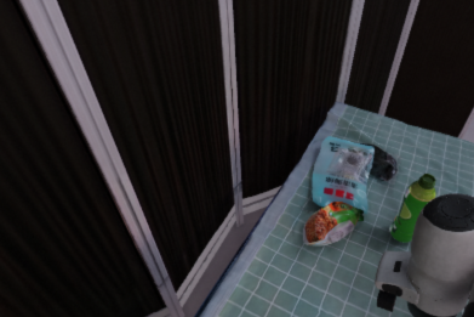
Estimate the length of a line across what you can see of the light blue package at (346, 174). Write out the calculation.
Physical size: about 16.8 cm
Edges: (312, 169), (368, 178)
Size in pixels = sqrt((368 - 312)^2 + (178 - 169)^2) = 57 px
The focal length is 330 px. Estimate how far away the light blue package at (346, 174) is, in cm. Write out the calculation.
Depth = focal length * physical size / size in pixels = 330 * 16.8 / 57 = 97.3 cm
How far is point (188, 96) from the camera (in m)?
0.936
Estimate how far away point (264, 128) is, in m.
1.341
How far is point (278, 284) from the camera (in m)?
0.757
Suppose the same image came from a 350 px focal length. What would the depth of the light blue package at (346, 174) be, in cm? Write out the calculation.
Depth = focal length * physical size / size in pixels = 350 * 16.8 / 57 = 103.2 cm
